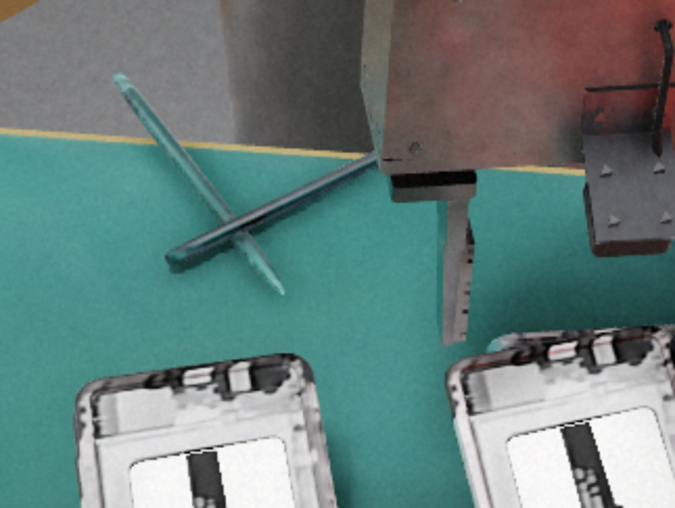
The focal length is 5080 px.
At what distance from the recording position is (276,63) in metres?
1.891

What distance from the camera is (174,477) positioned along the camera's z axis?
158.6 cm

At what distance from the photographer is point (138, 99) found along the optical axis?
176.0 centimetres

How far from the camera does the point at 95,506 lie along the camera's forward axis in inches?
62.07

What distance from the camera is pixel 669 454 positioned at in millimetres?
1612

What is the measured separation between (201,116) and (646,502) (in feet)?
2.356

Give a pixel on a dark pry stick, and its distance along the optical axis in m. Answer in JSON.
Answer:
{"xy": [276, 208], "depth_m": 1.724}

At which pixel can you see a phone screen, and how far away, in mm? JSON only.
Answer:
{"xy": [590, 450], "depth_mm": 1616}

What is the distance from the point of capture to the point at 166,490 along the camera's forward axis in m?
1.583

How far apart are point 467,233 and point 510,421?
0.091 m

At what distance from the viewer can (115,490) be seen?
158.2 centimetres

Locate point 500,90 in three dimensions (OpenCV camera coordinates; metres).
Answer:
(0.048, -0.048, 1.494)

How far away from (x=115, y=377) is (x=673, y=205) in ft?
0.684

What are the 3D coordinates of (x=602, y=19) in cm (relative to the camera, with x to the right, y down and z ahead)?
(7.7, -6.8, 148.0)

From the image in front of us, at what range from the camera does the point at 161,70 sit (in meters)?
2.309
